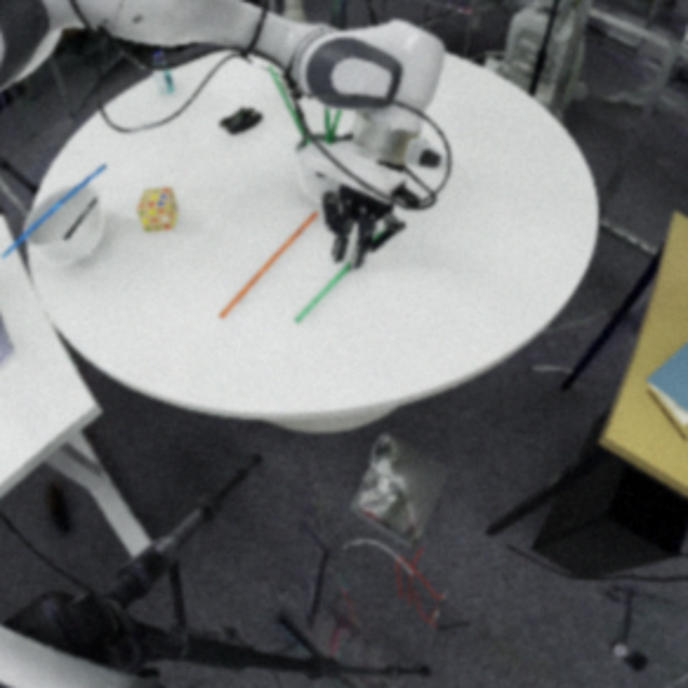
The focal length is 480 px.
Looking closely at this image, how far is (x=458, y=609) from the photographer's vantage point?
1076 mm

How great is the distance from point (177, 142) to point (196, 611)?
113.4cm

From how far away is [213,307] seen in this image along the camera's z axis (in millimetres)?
678

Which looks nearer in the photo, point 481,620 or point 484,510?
point 481,620

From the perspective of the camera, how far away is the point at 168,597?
109.6 centimetres

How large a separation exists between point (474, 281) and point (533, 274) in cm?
10.3

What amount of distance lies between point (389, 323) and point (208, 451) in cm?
87.3

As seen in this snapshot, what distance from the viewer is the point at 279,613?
1082 mm

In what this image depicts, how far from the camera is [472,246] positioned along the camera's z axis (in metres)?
0.739

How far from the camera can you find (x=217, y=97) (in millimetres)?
1012

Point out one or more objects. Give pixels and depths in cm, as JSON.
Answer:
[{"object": "patterned cube", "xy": [154, 203], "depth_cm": 72.6}]

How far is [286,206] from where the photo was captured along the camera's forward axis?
2.597ft

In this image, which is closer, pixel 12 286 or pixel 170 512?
pixel 12 286

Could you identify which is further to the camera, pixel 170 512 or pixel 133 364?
pixel 170 512

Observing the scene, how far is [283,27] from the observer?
0.512m

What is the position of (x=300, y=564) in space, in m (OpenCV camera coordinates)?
(-0.122, 0.574, 1.153)

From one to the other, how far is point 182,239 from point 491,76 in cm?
90.7

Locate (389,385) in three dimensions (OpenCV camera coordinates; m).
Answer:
(0.059, 0.053, 0.609)
